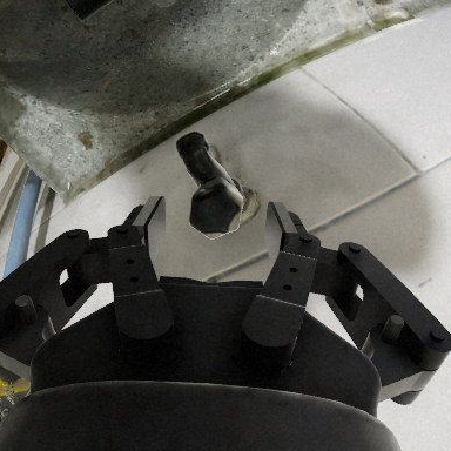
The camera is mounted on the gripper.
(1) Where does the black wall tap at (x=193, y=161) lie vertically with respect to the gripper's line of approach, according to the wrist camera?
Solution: 1.9 centimeters up
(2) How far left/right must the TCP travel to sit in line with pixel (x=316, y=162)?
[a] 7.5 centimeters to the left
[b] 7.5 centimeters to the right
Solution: b
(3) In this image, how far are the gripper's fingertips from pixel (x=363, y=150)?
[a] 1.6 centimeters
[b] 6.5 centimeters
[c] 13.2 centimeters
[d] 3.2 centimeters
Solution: c
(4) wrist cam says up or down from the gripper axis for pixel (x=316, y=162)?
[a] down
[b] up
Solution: b
